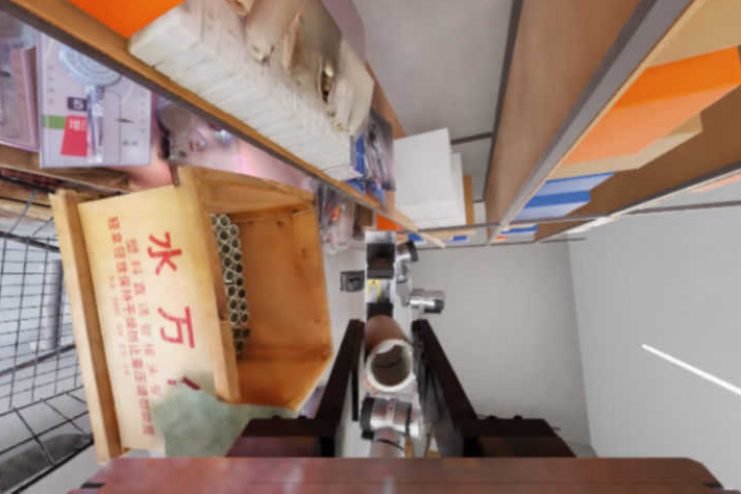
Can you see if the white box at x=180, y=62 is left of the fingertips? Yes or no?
yes
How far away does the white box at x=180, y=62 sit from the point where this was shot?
0.239 m
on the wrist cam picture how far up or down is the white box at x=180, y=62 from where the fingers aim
up: 0.230 m
